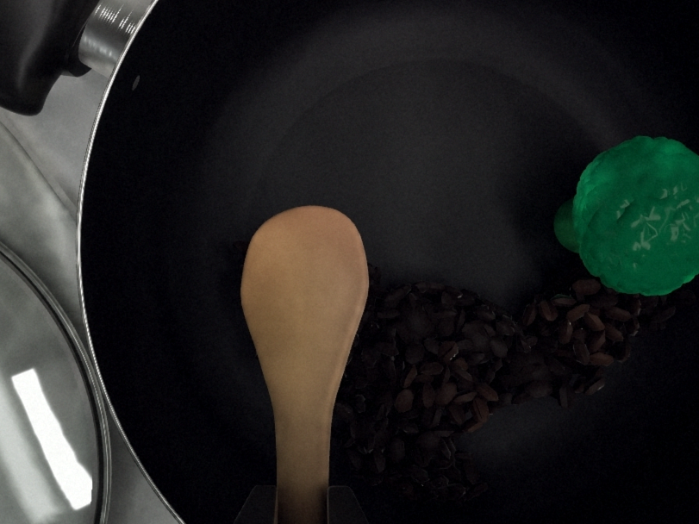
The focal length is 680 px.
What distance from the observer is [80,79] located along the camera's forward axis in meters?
0.293

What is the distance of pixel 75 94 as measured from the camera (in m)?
0.293

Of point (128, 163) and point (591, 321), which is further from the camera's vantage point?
point (591, 321)

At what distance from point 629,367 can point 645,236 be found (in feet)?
0.299

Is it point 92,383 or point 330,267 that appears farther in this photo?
point 92,383

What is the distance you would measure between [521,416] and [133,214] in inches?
7.21

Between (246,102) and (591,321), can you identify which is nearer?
(591,321)

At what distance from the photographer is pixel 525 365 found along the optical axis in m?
0.280

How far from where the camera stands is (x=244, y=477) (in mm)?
261

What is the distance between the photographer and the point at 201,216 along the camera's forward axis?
0.941 feet

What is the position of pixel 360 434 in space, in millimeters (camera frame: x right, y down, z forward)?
(4, 68, 273)

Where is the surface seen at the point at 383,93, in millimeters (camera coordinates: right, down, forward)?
(15, -73, 297)

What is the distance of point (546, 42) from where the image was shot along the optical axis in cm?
29.6

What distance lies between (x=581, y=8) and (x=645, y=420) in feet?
0.563

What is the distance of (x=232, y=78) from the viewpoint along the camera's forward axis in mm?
279

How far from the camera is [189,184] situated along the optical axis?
282 mm

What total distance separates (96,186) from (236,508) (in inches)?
4.56
